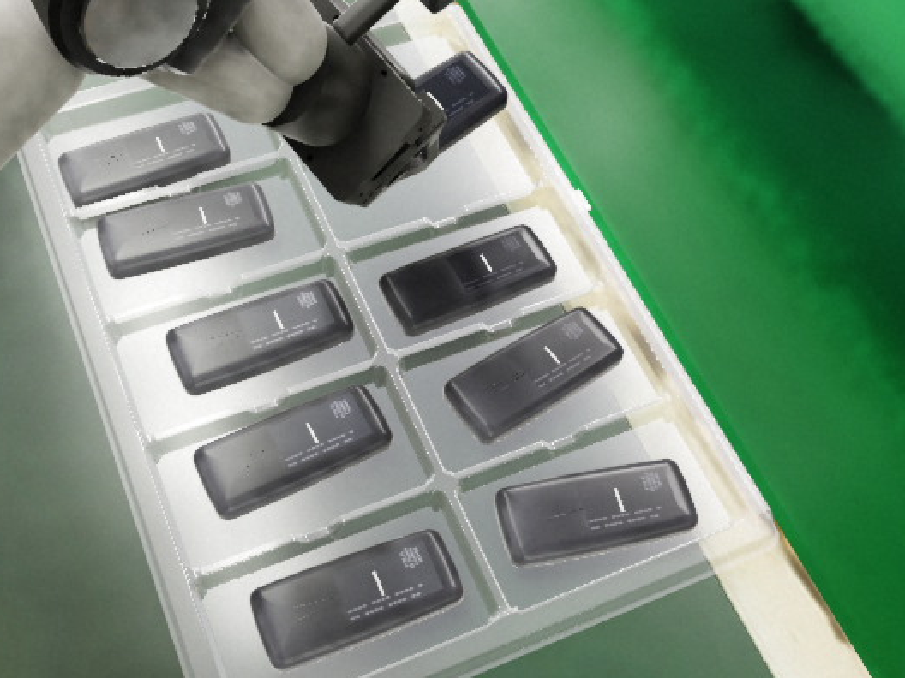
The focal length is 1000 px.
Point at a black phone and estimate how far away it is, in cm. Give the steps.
Location: (292, 339)
Opposite edges: (173, 365), (346, 307)
Size in the image = √((346 - 173)² + (365 - 307)²) = 182 px
Physical size ≈ 10.9 cm
Distance from the camera = focal length × physical size / size in the image = 1000 × 10.9 / 182 = 59.9 cm
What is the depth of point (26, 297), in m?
0.626
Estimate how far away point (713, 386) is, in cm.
61.9
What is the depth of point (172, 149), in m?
0.663
